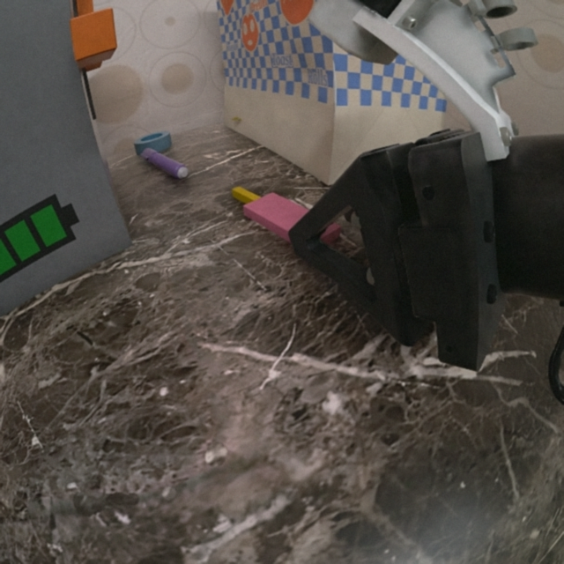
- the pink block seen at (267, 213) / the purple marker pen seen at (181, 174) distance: 11.7 cm
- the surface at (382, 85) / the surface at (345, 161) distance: 8.0 cm
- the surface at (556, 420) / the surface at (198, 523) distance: 16.2 cm
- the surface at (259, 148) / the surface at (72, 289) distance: 25.0 cm
